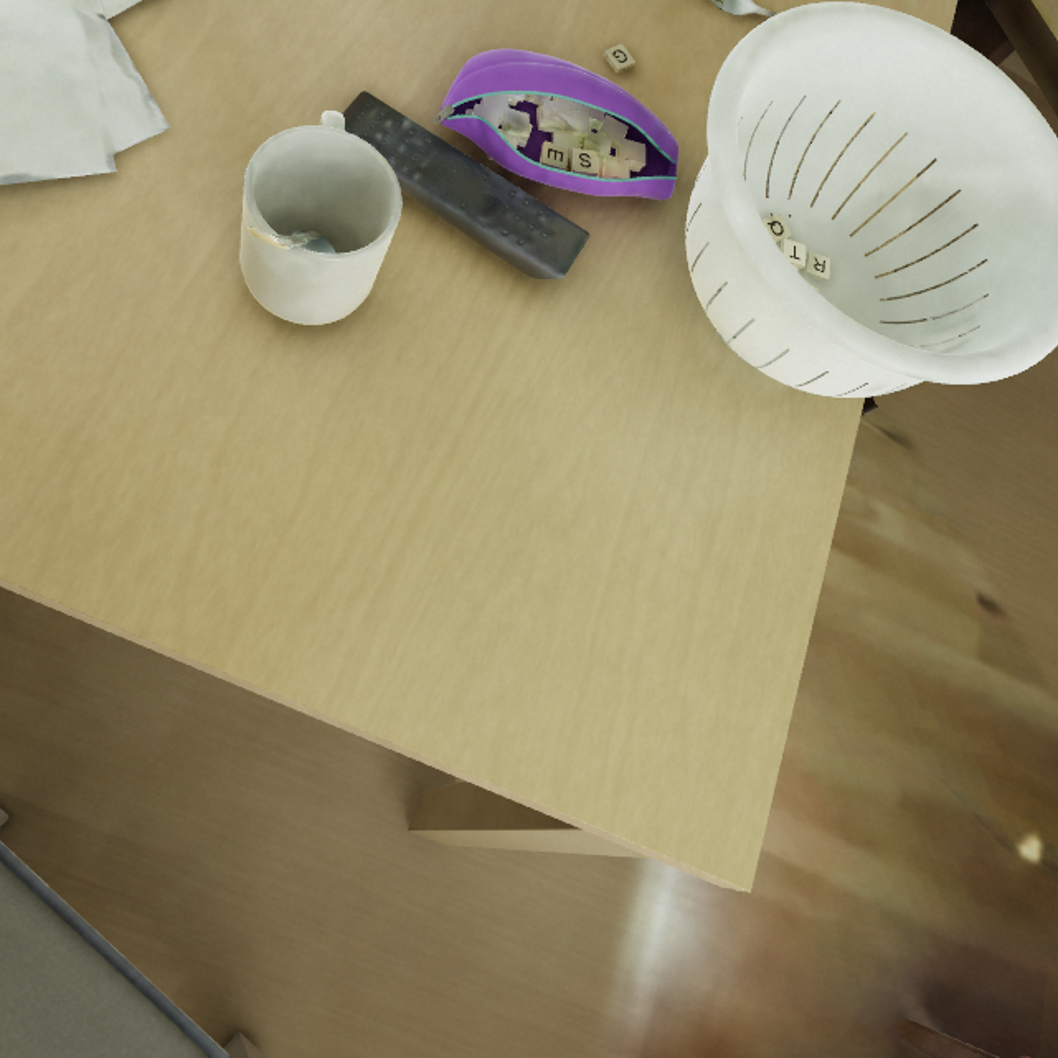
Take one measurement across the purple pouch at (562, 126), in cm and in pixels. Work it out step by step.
Real size ~ 17.3 cm
Edge pixels: (455, 78), (676, 178)
Size in pixels = sqrt((676 - 455)**2 + (178 - 78)**2) = 243 px
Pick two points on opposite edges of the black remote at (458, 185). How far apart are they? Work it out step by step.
Real size ~ 4.7 cm
Edge pixels: (439, 217), (475, 160)
Size in pixels = sqrt((475 - 439)**2 + (217 - 160)**2) = 67 px
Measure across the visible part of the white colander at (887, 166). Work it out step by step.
Real size ~ 24.8 cm
Edge pixels: (887, 8), (887, 392)
Size in pixels = 392 - 8 = 384 px
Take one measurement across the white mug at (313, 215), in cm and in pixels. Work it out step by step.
Real size ~ 11.4 cm
Edge pixels: (274, 314), (347, 132)
Size in pixels = sqrt((347 - 274)**2 + (314 - 132)**2) = 196 px
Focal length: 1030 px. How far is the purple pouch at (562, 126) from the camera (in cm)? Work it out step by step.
Distance from the camera = focal length * real size / size in pixels = 1030 * 17.3 / 243 = 73.3 cm
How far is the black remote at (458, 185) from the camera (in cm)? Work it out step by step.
Distance from the camera = focal length * real size / size in pixels = 1030 * 4.7 / 67 = 72.3 cm
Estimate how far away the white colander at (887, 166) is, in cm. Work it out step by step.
Distance from the camera = focal length * real size / size in pixels = 1030 * 24.8 / 384 = 66.5 cm
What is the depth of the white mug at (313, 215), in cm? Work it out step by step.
Distance from the camera = focal length * real size / size in pixels = 1030 * 11.4 / 196 = 59.9 cm
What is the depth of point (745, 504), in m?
0.692
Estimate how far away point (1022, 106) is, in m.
0.674
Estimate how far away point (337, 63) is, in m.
0.707
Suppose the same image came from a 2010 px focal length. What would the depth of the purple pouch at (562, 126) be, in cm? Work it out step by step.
Distance from the camera = focal length * real size / size in pixels = 2010 * 17.3 / 243 = 143.1 cm
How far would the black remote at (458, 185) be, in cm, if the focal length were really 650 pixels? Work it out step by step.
Distance from the camera = focal length * real size / size in pixels = 650 * 4.7 / 67 = 45.6 cm
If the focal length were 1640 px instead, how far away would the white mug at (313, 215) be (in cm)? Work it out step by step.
Distance from the camera = focal length * real size / size in pixels = 1640 * 11.4 / 196 = 95.4 cm
